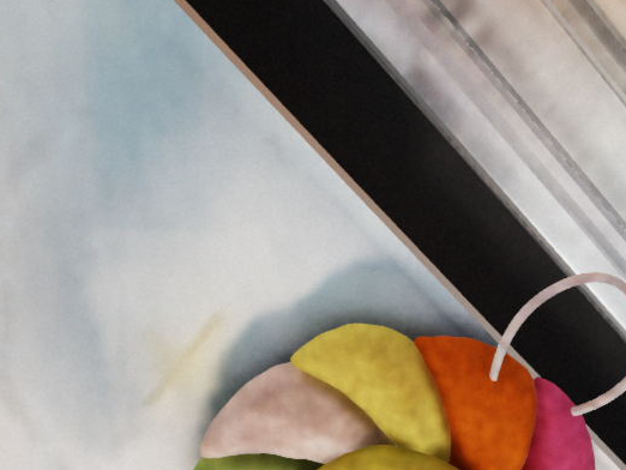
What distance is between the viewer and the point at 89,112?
0.095 metres

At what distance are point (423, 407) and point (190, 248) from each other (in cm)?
5.0

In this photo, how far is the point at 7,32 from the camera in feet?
0.304

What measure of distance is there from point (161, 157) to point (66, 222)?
21 mm

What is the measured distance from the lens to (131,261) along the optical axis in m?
0.102

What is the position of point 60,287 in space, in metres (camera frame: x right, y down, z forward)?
(-0.046, 0.009, 0.104)

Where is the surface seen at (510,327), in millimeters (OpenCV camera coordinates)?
(31, 15, 82)

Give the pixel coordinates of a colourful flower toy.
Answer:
(363, 457)

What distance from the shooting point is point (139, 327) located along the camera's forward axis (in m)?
0.105

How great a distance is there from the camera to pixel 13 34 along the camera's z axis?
0.093 metres

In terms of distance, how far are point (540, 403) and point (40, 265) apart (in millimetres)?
93

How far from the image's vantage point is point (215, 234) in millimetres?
99

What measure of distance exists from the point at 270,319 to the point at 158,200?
0.030 m

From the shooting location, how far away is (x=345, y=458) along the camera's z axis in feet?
0.300

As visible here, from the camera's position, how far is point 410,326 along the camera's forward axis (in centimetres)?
10.1
